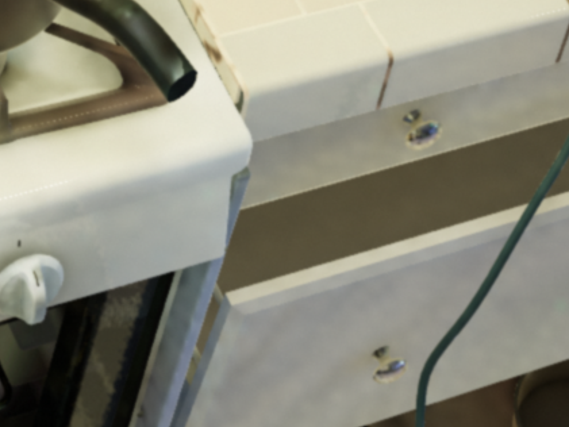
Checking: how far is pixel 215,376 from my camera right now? 2.02 m
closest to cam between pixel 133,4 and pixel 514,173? Pixel 133,4
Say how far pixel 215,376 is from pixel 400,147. 0.23 m
